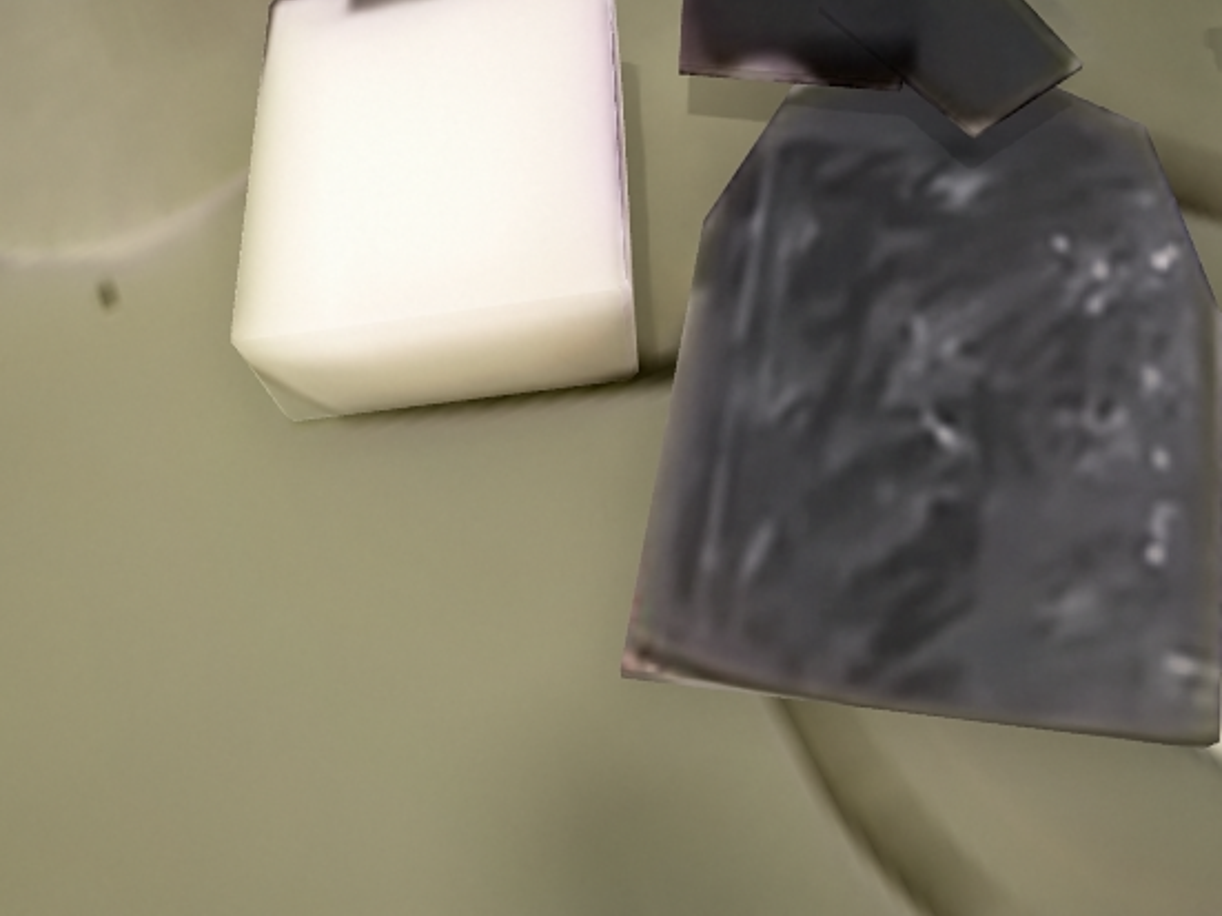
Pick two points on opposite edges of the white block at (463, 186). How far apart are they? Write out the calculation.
Physical span: about 4.8 cm
Endpoints: (244, 213), (624, 168)
Apparent span = sqrt((624 - 244)^2 + (213 - 168)^2) = 383 px
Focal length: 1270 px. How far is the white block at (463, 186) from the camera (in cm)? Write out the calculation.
Distance = focal length * physical span / apparent span = 1270 * 4.8 / 383 = 15.9 cm
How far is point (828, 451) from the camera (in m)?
0.158
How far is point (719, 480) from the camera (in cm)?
15.8
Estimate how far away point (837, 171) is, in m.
0.176
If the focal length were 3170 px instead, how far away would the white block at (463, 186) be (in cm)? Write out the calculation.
Distance = focal length * physical span / apparent span = 3170 * 4.8 / 383 = 39.7 cm
